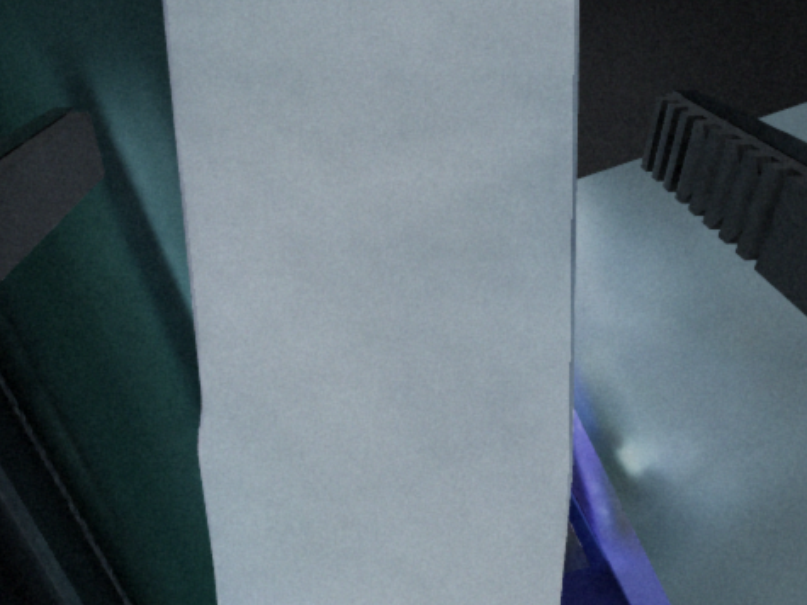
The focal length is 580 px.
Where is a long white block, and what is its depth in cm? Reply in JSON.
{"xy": [323, 126], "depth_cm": 9.8}
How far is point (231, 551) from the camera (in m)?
0.12
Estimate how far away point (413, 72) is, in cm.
9.5
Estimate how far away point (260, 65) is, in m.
0.10
